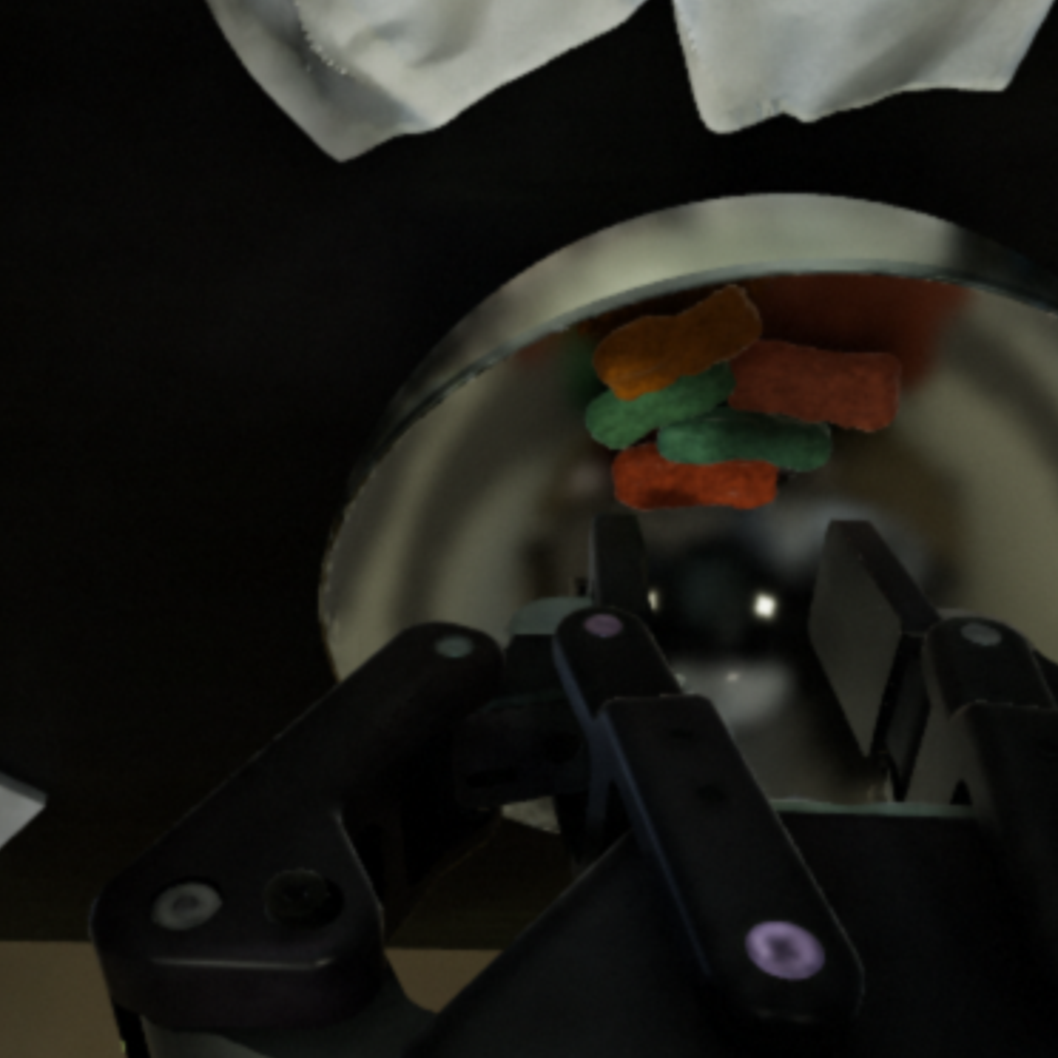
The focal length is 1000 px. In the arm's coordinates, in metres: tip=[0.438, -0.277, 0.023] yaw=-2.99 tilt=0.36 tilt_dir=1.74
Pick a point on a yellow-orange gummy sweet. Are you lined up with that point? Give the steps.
Yellow-orange gummy sweet: at (621, 354)
Where the gripper would land: (706, 464)
Offset right in the image ~ -0.018 m
Offset up in the image ~ 0.025 m
Image right, in the arm's axes = (cos(yaw), sin(yaw)) = (cos(-2.99), sin(-2.99)) = (-0.989, -0.151)
Image up, in the arm's axes = (-sin(yaw), cos(yaw)) = (0.151, -0.989)
Move = offset right * image right + offset up * image up = -0.018 * (-0.989, -0.151) + 0.025 * (0.151, -0.989) = (0.022, -0.022) m
New position = tip + move = (0.438, -0.277) + (0.022, -0.022) = (0.460, -0.299) m
Length of the move = sqrt(0.022**2 + (-0.022)**2) = 0.031 m
Lined up (within 0.02 m)? 0.031 >= 0.02, so no
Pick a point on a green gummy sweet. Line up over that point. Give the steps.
Green gummy sweet: at (624, 422)
Where the gripper would land: (706, 464)
Offset right in the image ~ -0.017 m
Offset up in the image ~ 0.009 m
Image right, in the arm's axes = (cos(yaw), sin(yaw)) = (cos(-2.99), sin(-2.99)) = (-0.989, -0.151)
Image up, in the arm's axes = (-sin(yaw), cos(yaw)) = (0.151, -0.989)
Move = offset right * image right + offset up * image up = -0.017 * (-0.989, -0.151) + 0.009 * (0.151, -0.989) = (0.018, -0.006) m
New position = tip + move = (0.438, -0.277) + (0.018, -0.006) = (0.456, -0.283) m
Length of the move = sqrt(0.018**2 + (-0.006)**2) = 0.019 m
Lined up already (within 0.02 m)? 0.019 < 0.02, so yes
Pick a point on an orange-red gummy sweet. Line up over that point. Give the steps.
Orange-red gummy sweet: at (726, 484)
Where the gripper would land: (706, 464)
Offset right in the image ~ 0.004 m
Offset up in the image ~ -0.005 m
Image right, in the arm's axes = (cos(yaw), sin(yaw)) = (cos(-2.99), sin(-2.99)) = (-0.989, -0.151)
Image up, in the arm's axes = (-sin(yaw), cos(yaw)) = (0.151, -0.989)
Move = offset right * image right + offset up * image up = 0.004 * (-0.989, -0.151) + (-0.005) * (0.151, -0.989) = (-0.005, 0.004) m
New position = tip + move = (0.438, -0.277) + (-0.005, 0.004) = (0.433, -0.273) m
Length of the move = sqrt((-0.005)**2 + 0.004**2) = 0.006 m
Lined up already (within 0.02 m)? 0.006 < 0.02, so yes
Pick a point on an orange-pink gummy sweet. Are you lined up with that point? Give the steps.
Orange-pink gummy sweet: at (766, 385)
Where the gripper would land: (706, 464)
Offset right in the image ~ 0.008 m
Offset up in the image ~ 0.017 m
Image right, in the arm's axes = (cos(yaw), sin(yaw)) = (cos(-2.99), sin(-2.99)) = (-0.989, -0.151)
Image up, in the arm's axes = (-sin(yaw), cos(yaw)) = (0.151, -0.989)
Move = offset right * image right + offset up * image up = 0.008 * (-0.989, -0.151) + 0.017 * (0.151, -0.989) = (-0.005, -0.018) m
New position = tip + move = (0.438, -0.277) + (-0.005, -0.018) = (0.433, -0.295) m
Length of the move = sqrt((-0.005)**2 + (-0.018)**2) = 0.019 m
Lined up (within 0.02 m)? 0.019 < 0.02, so yes
